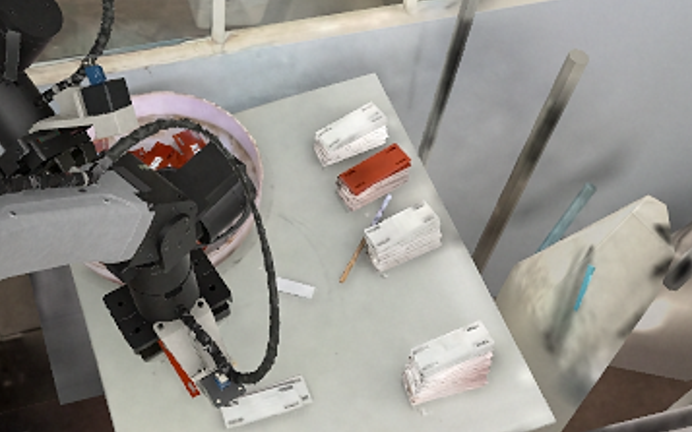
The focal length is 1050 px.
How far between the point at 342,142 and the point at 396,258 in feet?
0.46

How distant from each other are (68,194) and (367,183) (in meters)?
0.45

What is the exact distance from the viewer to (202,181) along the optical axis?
2.805 ft

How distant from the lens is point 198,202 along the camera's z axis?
0.84 metres

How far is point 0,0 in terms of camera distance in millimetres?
877

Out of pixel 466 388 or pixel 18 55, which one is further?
pixel 466 388

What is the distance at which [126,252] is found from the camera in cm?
75.8

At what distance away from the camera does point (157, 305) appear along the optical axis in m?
0.89

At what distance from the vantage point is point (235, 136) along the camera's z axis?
1.16 m

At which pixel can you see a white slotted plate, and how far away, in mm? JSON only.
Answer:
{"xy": [274, 401], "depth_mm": 1000}

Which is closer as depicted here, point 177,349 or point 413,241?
point 177,349

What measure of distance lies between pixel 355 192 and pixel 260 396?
23.5cm

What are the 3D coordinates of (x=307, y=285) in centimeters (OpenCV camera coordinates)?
(-4.0, 7.2, 107.4)

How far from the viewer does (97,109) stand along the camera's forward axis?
900 mm

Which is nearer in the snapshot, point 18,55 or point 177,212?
point 177,212

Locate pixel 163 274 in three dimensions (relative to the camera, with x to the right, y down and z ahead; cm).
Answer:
(-14.8, 4.7, 85.0)

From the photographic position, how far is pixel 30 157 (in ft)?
3.01

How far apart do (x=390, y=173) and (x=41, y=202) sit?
0.50 m
